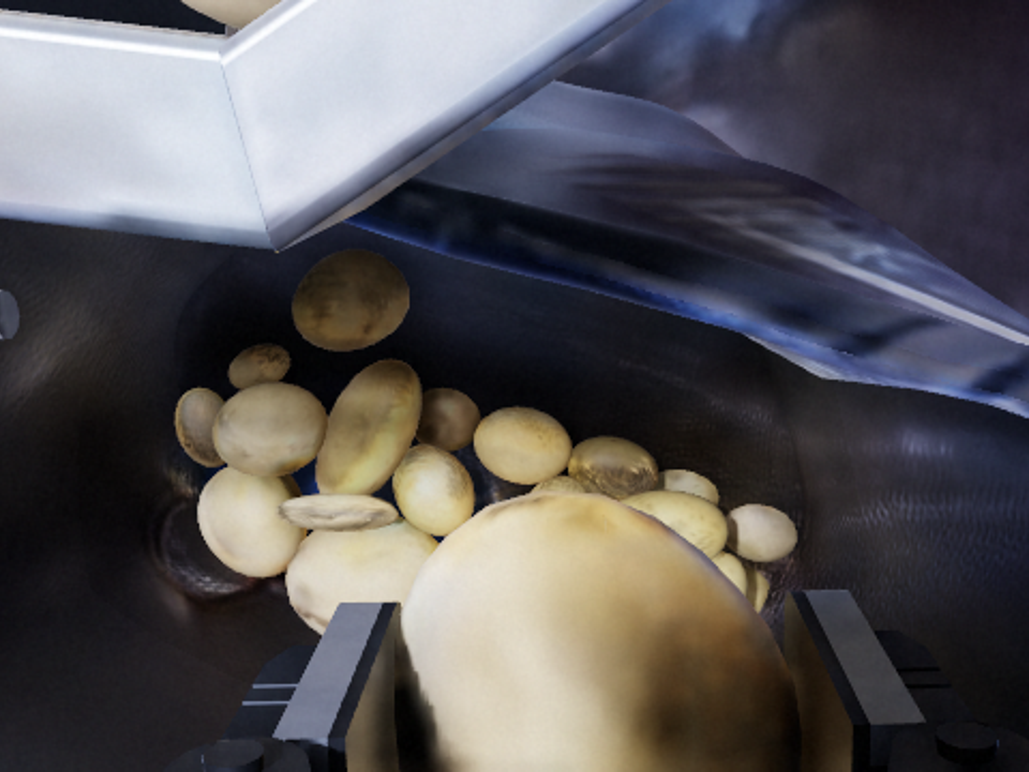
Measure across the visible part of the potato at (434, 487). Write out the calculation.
Real span ≈ 3.2 cm
Opposite edges: (405, 517), (460, 462)
Span in the image = √((460 - 405)² + (517 - 462)²) = 78 px
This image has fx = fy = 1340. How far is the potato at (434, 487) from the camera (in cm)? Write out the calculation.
Distance from the camera = focal length × real span / span in the image = 1340 × 3.2 / 78 = 55.0 cm
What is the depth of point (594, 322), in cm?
53.2
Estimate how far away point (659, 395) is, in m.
0.548
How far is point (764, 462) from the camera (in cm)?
56.0
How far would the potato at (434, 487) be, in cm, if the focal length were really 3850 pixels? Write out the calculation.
Distance from the camera = focal length × real span / span in the image = 3850 × 3.2 / 78 = 157.9 cm
